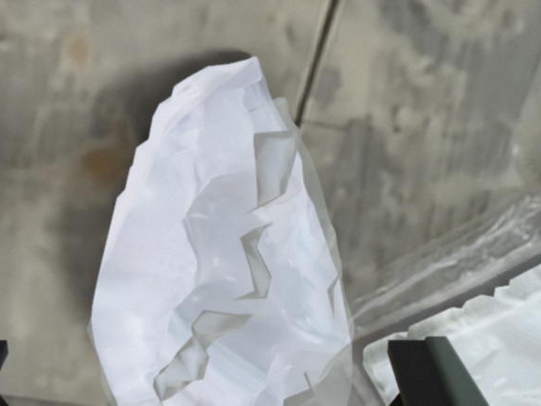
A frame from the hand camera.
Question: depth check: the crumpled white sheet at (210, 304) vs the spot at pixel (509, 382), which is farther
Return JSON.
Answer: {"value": "spot at pixel (509, 382)"}

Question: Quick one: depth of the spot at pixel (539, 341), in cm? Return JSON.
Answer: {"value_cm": 41}

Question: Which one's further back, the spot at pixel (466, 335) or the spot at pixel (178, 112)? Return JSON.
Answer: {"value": "spot at pixel (466, 335)"}

